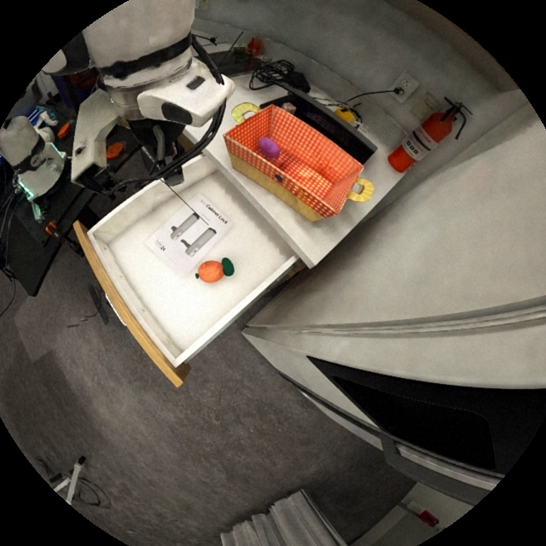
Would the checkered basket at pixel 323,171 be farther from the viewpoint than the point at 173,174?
Yes.

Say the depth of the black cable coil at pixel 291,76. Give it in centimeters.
58.8 cm.

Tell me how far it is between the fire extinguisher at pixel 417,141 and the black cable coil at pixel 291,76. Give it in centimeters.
54.4 cm.

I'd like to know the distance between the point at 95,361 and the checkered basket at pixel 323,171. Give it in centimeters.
151.7 cm.

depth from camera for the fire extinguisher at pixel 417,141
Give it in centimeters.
47.0 cm.

